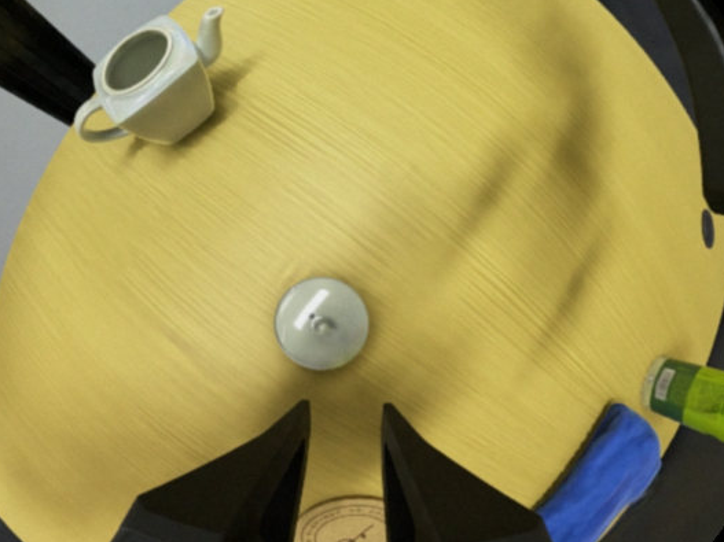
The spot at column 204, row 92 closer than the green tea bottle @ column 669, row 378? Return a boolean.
True
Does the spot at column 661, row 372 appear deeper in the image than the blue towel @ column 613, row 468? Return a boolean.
True
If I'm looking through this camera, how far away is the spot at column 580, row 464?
20.3 cm
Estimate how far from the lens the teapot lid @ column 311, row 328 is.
17.8 cm
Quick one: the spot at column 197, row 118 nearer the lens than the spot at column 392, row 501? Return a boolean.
False
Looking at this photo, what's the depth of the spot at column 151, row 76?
11.2 cm
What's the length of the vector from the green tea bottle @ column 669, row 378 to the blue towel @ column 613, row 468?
11.1 cm
